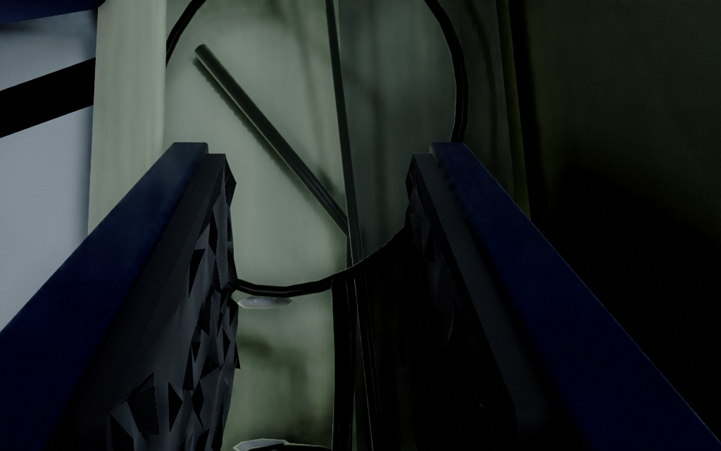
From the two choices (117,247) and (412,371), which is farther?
(412,371)

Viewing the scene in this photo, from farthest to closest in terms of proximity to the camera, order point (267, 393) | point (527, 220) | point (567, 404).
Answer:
1. point (267, 393)
2. point (527, 220)
3. point (567, 404)

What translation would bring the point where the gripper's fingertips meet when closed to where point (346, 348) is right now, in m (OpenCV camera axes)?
(0.003, 0.011, 0.012)

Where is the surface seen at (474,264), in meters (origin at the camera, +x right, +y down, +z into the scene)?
(0.008, 0.003, 0.057)

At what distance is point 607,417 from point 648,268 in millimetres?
67

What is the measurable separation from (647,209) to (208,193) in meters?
0.056

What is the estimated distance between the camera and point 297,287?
0.108 meters

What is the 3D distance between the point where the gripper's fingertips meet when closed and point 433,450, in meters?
0.030

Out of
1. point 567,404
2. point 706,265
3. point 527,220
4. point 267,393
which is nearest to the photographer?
point 567,404

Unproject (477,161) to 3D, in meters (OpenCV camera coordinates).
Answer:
(0.011, -0.006, 0.080)

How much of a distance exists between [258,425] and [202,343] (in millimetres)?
53

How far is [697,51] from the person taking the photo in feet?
0.330

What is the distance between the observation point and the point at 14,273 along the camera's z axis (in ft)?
0.415

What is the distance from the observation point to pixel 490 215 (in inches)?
2.53

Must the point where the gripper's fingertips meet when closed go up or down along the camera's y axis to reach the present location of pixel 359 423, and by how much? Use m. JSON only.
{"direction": "down", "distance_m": 0.024}

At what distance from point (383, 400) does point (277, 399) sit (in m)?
0.015

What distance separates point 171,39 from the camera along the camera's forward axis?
123 millimetres

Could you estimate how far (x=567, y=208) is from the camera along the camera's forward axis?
0.108 m

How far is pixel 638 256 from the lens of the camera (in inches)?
3.97

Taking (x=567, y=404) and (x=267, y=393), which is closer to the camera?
(x=567, y=404)

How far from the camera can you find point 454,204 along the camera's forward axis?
7.0 cm

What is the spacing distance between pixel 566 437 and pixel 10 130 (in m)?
0.118

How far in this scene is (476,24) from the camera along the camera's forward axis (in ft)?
0.400

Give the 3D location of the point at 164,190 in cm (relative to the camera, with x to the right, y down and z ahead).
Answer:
(-1.7, -0.3, 7.0)

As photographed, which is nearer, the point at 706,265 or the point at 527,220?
the point at 527,220

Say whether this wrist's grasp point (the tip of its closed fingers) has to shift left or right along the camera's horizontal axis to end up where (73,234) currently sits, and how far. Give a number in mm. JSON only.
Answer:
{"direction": "left", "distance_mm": 40}

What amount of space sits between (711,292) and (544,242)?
4.5 cm
